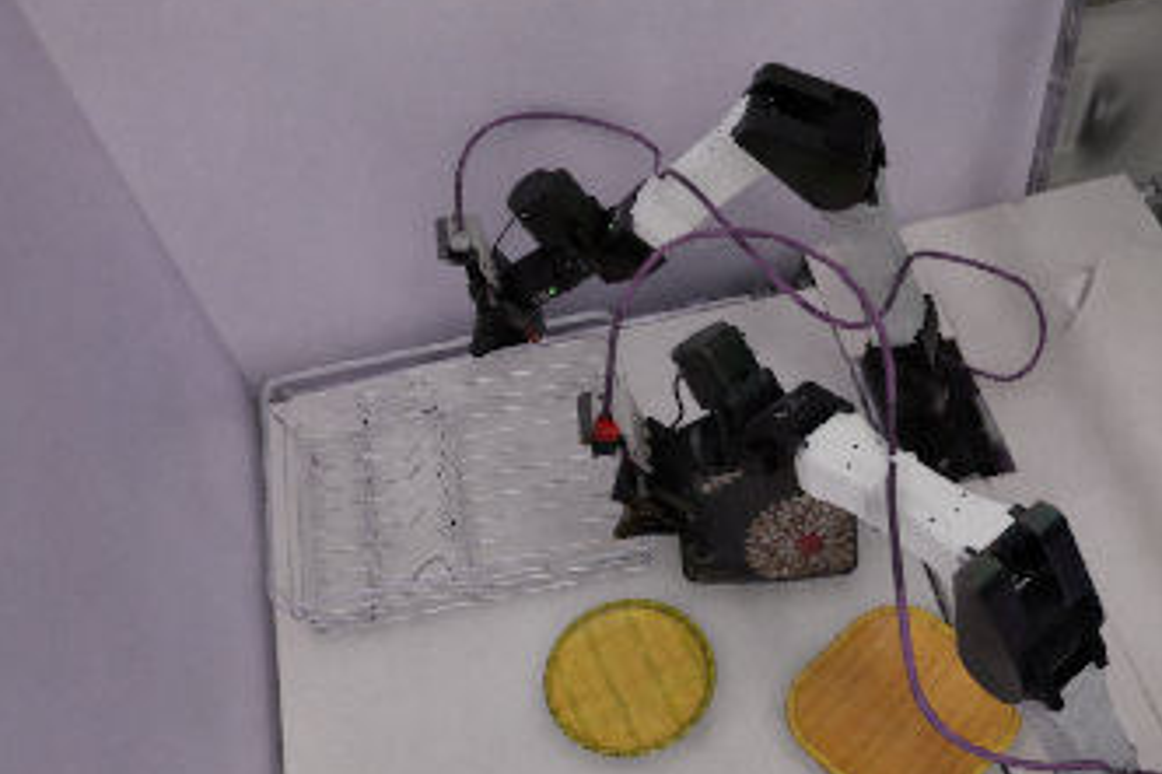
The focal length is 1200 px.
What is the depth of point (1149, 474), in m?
1.34
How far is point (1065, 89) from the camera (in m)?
1.44
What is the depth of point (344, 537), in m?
1.39
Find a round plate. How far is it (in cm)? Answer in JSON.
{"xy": [624, 674], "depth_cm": 126.5}
